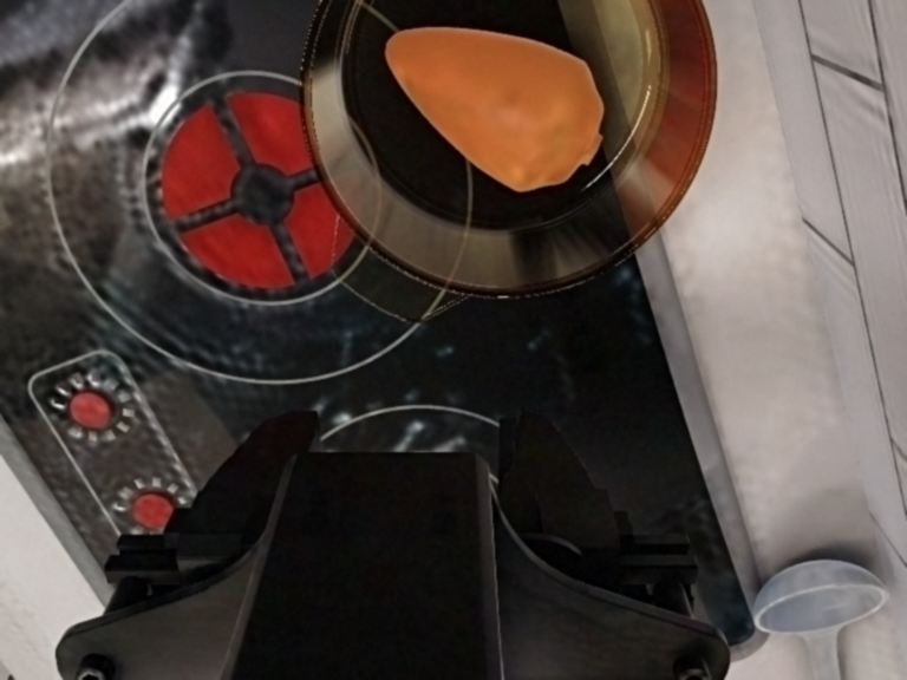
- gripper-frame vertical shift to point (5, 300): 0.010 m up
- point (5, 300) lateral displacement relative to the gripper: 0.111 m left
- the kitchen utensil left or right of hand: Right
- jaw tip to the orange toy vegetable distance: 0.080 m
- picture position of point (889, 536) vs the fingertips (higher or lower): Lower
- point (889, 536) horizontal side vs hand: Right
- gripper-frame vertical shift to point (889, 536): 0.058 m down
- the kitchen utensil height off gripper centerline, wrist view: 0.096 m down
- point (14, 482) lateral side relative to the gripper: Left
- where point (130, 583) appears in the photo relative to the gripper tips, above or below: Below
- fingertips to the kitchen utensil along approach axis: 0.062 m
